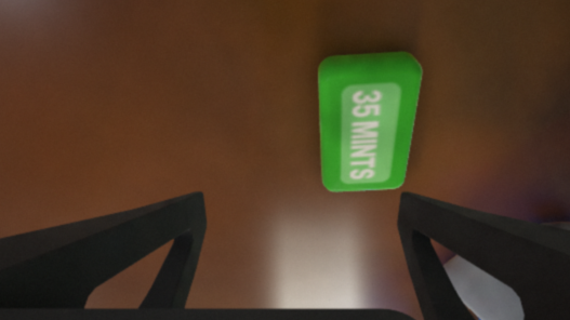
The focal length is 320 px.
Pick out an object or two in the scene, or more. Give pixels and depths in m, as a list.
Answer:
- green small pack (383, 101): 0.154 m

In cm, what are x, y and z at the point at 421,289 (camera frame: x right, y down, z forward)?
(4.0, 3.8, 9.5)

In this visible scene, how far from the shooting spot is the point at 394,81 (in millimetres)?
148

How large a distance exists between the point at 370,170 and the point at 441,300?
3.88 inches

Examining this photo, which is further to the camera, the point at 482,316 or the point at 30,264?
the point at 482,316

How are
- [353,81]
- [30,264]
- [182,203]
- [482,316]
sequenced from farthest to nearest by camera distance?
[482,316], [353,81], [182,203], [30,264]

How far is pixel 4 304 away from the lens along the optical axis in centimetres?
4.3

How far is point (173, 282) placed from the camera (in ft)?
0.314

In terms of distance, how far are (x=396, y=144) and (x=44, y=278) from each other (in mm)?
155

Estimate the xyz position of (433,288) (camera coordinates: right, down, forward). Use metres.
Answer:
(0.042, 0.036, 0.091)

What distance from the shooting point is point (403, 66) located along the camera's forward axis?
145 mm

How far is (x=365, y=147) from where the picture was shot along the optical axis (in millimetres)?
172

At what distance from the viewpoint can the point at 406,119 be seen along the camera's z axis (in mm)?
160

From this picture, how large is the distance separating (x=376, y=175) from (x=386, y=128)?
0.105ft

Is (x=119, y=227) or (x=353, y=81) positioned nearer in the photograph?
(x=119, y=227)

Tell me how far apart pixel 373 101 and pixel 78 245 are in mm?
132

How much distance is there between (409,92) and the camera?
0.151 meters

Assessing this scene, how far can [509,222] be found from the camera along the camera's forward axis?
2.55 inches
